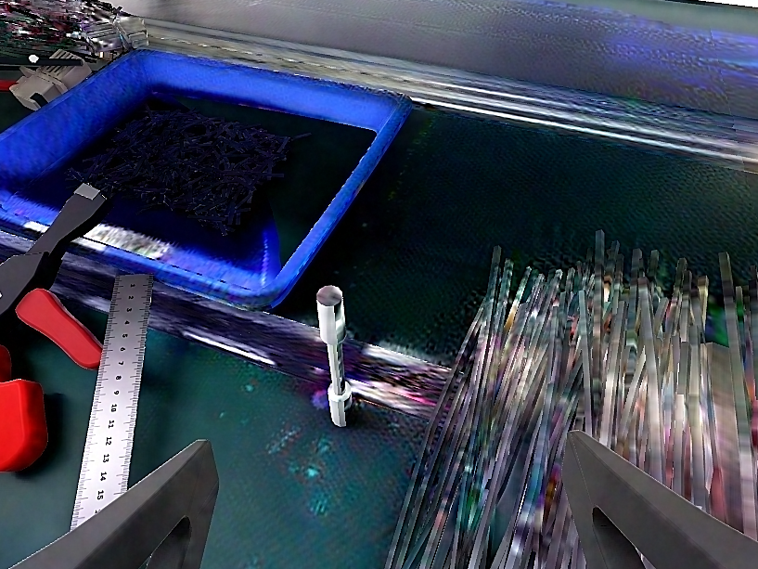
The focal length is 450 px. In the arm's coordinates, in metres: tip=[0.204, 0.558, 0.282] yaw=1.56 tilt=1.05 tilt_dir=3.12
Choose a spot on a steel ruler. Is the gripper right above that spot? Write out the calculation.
Steel ruler: at (95, 478)
Where the gripper would land: (387, 550)
Offset right in the picture ≈ -0.173 m
Offset up in the picture ≈ 0.037 m
Picture right, in the arm's axes = (cos(yaw), sin(yaw)) = (cos(1.56), sin(1.56)) = (0.011, 1.000)
Picture up, in the arm's axes = (-sin(yaw), cos(yaw)) = (-1.000, 0.011)
Move = offset right × picture right + offset up × picture up = -0.173 × (0.011, 1.000) + 0.037 × (-1.000, 0.011) = (-0.039, -0.173) m
New position = tip + move = (0.204, 0.558) + (-0.039, -0.173) = (0.165, 0.385) m
Length of the move = √((-0.039)² + (-0.173)²) = 0.177 m
Lined up (within 0.02 m)? 0.177 ≥ 0.02, so no
